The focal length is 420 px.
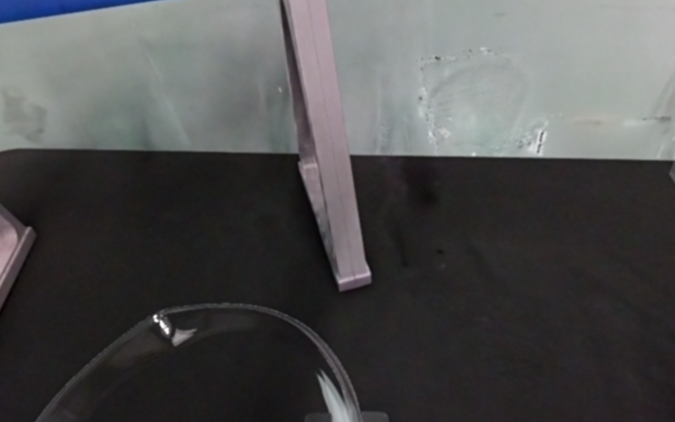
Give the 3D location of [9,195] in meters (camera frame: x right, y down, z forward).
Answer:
(-0.356, -0.018, 0.461)

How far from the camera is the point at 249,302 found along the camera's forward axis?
12.60 inches

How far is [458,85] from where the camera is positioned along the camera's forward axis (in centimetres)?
39.1

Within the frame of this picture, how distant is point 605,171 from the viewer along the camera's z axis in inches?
15.48

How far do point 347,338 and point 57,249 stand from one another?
282mm

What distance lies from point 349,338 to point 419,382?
0.172 feet

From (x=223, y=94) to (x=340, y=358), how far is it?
302 millimetres

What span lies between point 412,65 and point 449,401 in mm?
280

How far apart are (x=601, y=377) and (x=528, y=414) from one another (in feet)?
0.169

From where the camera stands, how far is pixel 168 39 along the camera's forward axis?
1.356 ft

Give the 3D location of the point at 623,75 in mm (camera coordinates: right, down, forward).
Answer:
(249, -118, 357)

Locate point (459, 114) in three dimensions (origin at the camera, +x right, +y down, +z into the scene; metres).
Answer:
(0.121, -0.096, 0.411)

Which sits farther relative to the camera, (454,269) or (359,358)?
(454,269)

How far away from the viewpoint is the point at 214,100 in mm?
452

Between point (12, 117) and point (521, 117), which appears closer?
point (521, 117)

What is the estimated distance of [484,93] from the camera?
391 millimetres

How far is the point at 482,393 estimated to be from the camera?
9.99 inches

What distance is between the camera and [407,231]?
359 mm

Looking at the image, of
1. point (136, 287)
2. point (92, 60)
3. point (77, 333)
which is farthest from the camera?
point (92, 60)

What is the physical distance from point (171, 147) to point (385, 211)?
0.943 ft

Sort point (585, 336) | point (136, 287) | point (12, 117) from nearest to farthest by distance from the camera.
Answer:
1. point (585, 336)
2. point (136, 287)
3. point (12, 117)

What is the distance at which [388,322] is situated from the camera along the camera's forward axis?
0.969ft

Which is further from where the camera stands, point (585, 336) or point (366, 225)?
point (366, 225)
